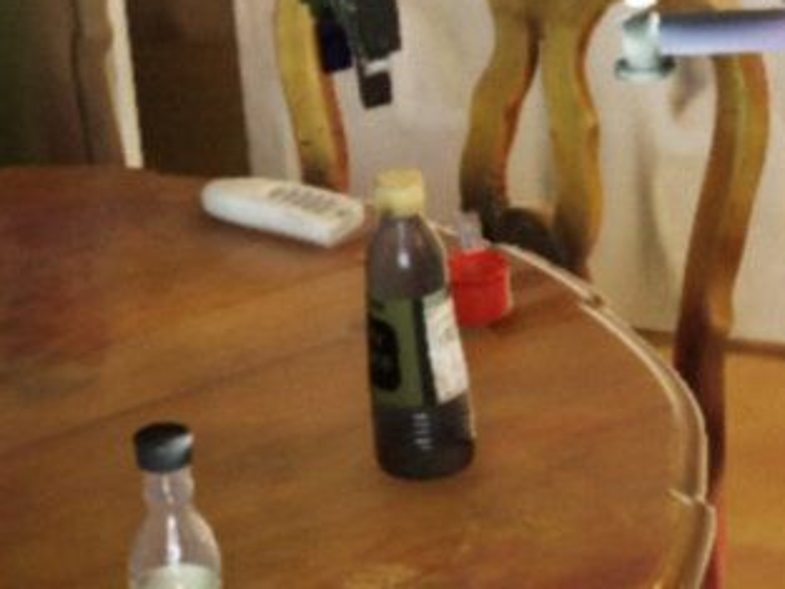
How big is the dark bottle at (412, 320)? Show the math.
Physical size ≈ 18.5 cm
Endpoints: (403, 215), (427, 480)
Apparent size = √((427 − 403)² + (480 − 215)²) = 266 px
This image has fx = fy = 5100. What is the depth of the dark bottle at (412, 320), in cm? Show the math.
Depth = focal length × physical size ÷ apparent size = 5100 × 18.5 ÷ 266 = 354.7 cm
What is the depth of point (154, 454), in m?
3.04
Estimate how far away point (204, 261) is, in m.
3.79
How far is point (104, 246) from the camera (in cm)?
383.0
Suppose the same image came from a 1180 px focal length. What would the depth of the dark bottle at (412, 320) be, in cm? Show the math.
Depth = focal length × physical size ÷ apparent size = 1180 × 18.5 ÷ 266 = 82.1 cm
